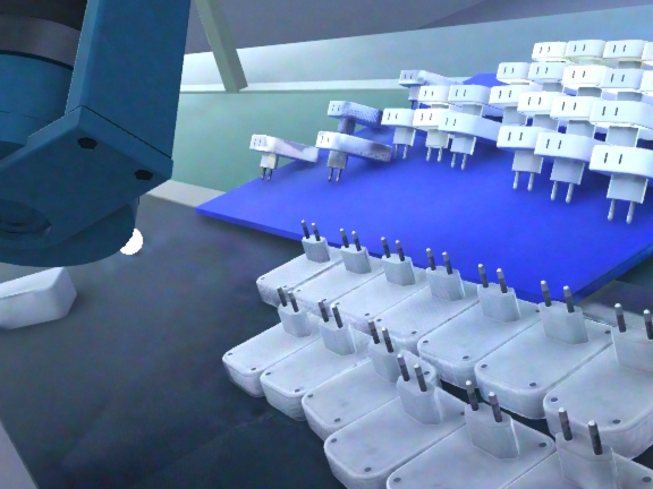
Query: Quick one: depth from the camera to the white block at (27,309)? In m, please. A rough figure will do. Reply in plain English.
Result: Estimated at 0.93 m.
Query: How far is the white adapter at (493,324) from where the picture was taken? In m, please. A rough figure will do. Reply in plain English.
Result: That's 0.60 m.
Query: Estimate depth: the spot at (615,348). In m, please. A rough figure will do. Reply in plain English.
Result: 0.51 m.
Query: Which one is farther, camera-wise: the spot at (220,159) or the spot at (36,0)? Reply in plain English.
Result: I'd go with the spot at (220,159).
